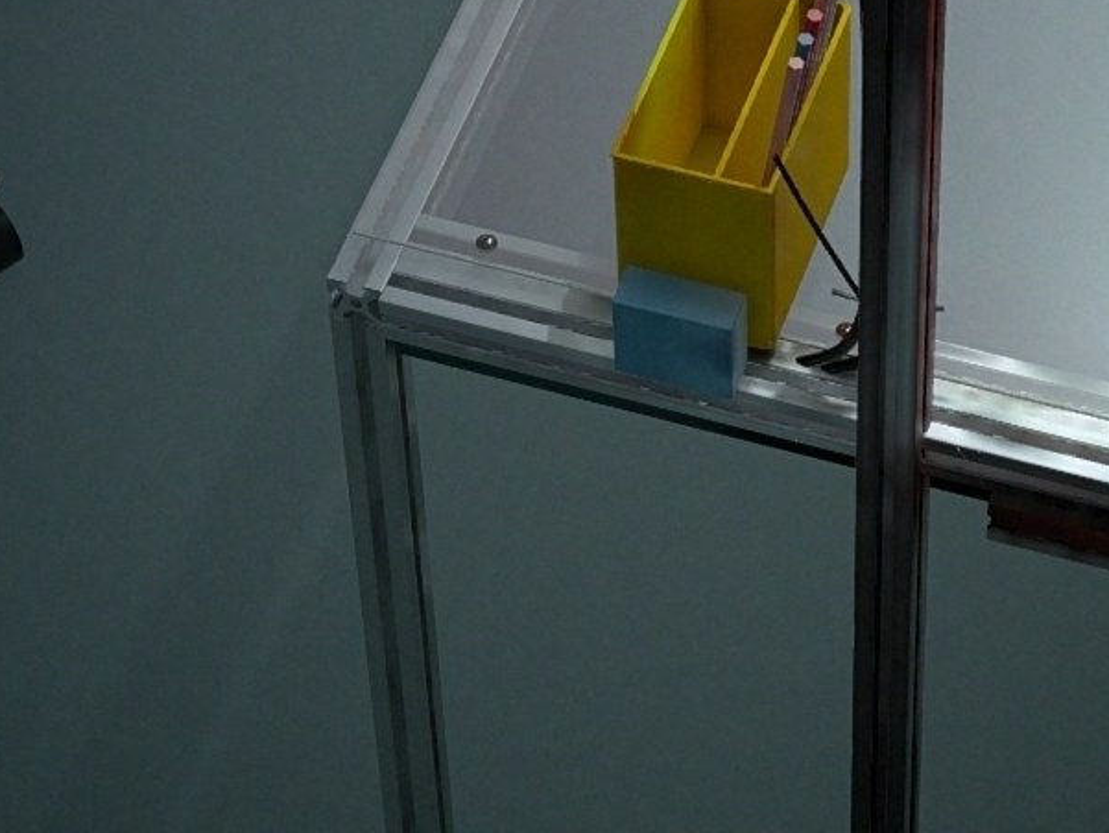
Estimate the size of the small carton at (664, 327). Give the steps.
Real size: about 6.8 cm
Edge pixels: (613, 315), (747, 349)
Size in the image = sqrt((747 - 613)^2 + (349 - 315)^2) = 138 px
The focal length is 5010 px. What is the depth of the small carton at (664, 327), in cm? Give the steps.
Distance from the camera = focal length * real size / size in the image = 5010 * 6.8 / 138 = 246.9 cm
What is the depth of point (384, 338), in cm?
248.1
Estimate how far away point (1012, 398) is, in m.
2.407
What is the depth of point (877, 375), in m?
2.340
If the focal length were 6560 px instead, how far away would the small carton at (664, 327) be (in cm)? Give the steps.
Distance from the camera = focal length * real size / size in the image = 6560 * 6.8 / 138 = 323.2 cm
